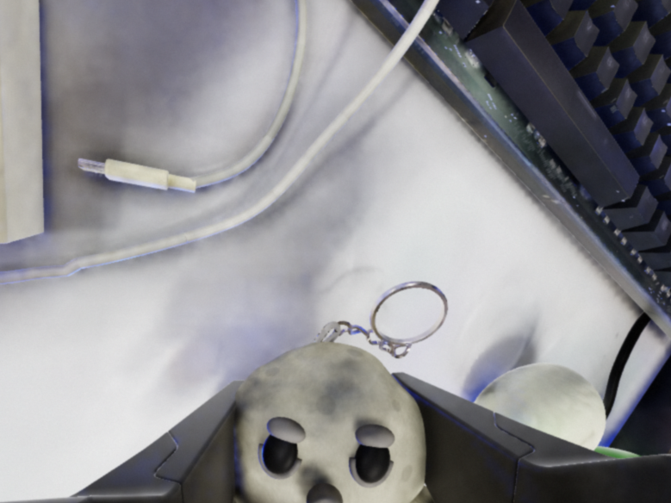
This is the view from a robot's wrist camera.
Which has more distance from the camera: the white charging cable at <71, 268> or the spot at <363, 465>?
The white charging cable at <71, 268>.
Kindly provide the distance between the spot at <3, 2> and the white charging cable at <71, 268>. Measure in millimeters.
70 mm.
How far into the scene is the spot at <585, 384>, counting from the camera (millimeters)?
196 mm.
